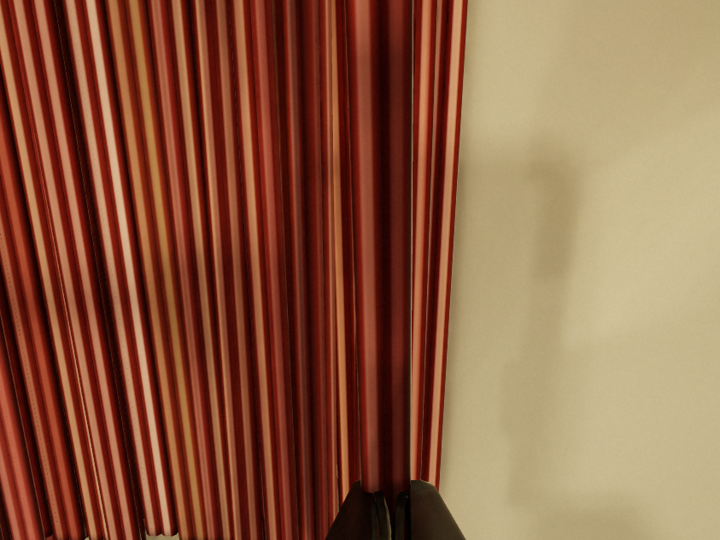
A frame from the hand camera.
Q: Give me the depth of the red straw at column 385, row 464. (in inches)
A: 3.6 inches.
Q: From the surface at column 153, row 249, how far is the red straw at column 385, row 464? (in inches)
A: 2.1 inches.
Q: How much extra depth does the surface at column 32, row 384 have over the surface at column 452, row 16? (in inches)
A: 0.9 inches.
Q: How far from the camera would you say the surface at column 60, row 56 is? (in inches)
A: 4.3 inches.
